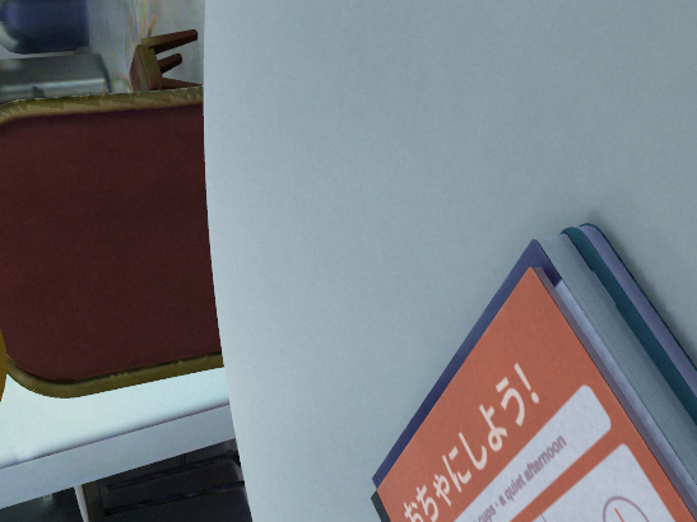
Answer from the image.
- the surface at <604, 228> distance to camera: 24.1 centimetres
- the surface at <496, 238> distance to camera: 29.1 centimetres
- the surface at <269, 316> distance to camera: 52.2 centimetres
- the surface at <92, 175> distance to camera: 102.2 centimetres
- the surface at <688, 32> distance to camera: 20.2 centimetres
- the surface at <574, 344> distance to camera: 23.0 centimetres
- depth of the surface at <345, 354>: 42.8 centimetres
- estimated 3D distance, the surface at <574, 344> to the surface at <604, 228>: 3.7 centimetres
